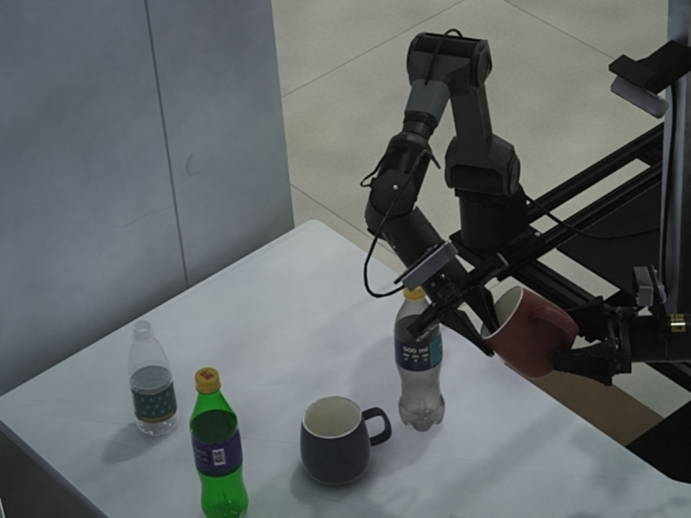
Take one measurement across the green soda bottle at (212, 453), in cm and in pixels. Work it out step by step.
Real size ≈ 6.1 cm
Endpoints: (193, 456), (242, 449)
Size in the image = √((242 − 193)² + (456 − 449)²) = 49 px
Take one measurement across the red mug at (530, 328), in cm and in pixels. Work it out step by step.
Real size ≈ 9.0 cm
Endpoints: (505, 361), (551, 302)
Size in the image = √((551 − 505)² + (361 − 302)²) = 75 px
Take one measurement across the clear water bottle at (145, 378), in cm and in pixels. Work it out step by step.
Real size ≈ 5.8 cm
Endpoints: (128, 381), (171, 374)
Size in the image = √((171 − 128)² + (381 − 374)²) = 44 px
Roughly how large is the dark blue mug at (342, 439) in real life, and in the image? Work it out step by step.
Real size ≈ 11.1 cm
Endpoints: (329, 484), (353, 402)
Size in the image = √((353 − 329)² + (484 − 402)²) = 85 px
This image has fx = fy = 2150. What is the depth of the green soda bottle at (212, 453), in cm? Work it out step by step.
Distance = focal length × real size ÷ size in the image = 2150 × 6.1 ÷ 49 = 267.7 cm
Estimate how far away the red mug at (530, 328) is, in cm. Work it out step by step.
Distance = focal length × real size ÷ size in the image = 2150 × 9.0 ÷ 75 = 258.0 cm
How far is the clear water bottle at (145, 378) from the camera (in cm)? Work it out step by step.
Distance = focal length × real size ÷ size in the image = 2150 × 5.8 ÷ 44 = 283.4 cm
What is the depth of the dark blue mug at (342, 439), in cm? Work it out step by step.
Distance = focal length × real size ÷ size in the image = 2150 × 11.1 ÷ 85 = 280.8 cm
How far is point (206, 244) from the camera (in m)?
3.191
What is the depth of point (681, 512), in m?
2.730
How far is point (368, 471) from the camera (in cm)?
282.4
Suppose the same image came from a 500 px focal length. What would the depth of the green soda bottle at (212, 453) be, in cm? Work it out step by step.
Distance = focal length × real size ÷ size in the image = 500 × 6.1 ÷ 49 = 62.2 cm
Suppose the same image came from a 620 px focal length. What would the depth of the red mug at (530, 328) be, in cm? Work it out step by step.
Distance = focal length × real size ÷ size in the image = 620 × 9.0 ÷ 75 = 74.4 cm
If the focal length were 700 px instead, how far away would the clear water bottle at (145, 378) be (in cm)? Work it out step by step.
Distance = focal length × real size ÷ size in the image = 700 × 5.8 ÷ 44 = 92.3 cm
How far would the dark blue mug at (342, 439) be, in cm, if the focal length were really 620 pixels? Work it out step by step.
Distance = focal length × real size ÷ size in the image = 620 × 11.1 ÷ 85 = 81.0 cm
